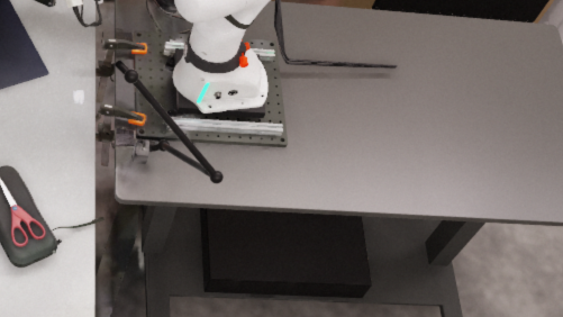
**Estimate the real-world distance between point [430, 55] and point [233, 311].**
Best guess: 0.97m.

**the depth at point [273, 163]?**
2.34m or so.

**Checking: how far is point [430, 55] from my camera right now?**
Approximately 2.63m.

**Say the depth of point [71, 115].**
2.34m or so.

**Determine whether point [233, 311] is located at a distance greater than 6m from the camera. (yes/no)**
no

